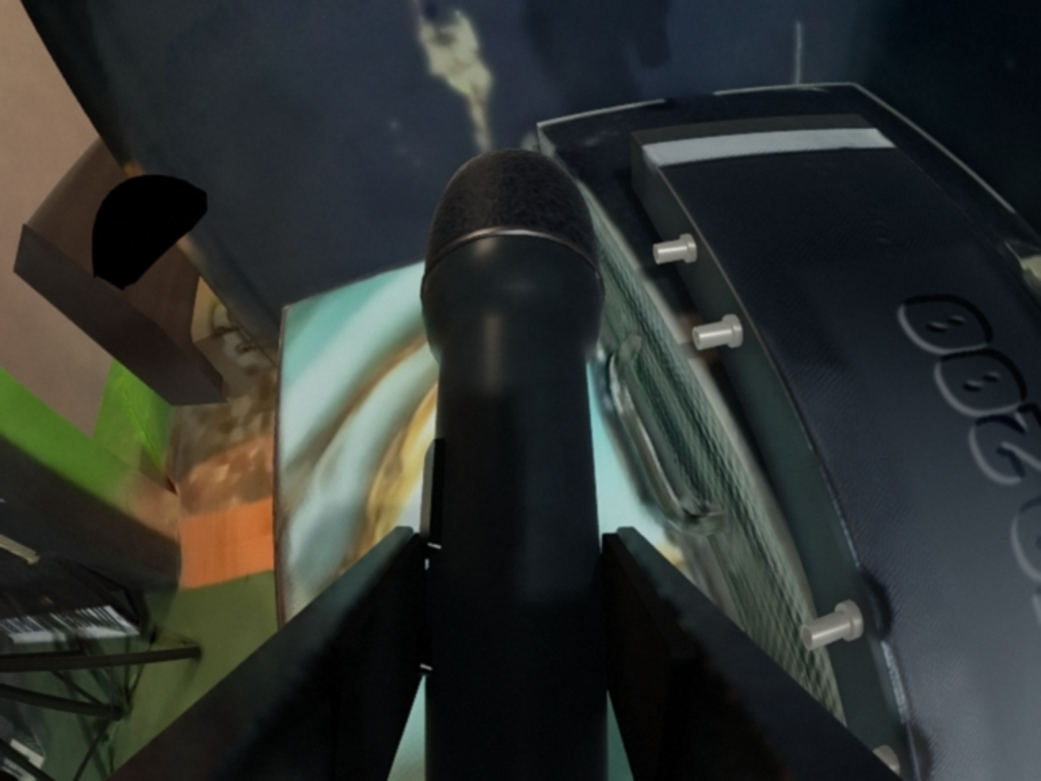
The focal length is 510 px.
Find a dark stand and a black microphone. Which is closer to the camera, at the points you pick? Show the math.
Dark stand: pixel (33, 665), depth ≈ 62.0 cm
Black microphone: pixel (496, 362), depth ≈ 10.3 cm
Compare the depths: 10.3 < 62.0
Closer to the camera: black microphone
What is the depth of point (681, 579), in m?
0.069
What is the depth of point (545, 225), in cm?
11.7
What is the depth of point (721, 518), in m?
0.235
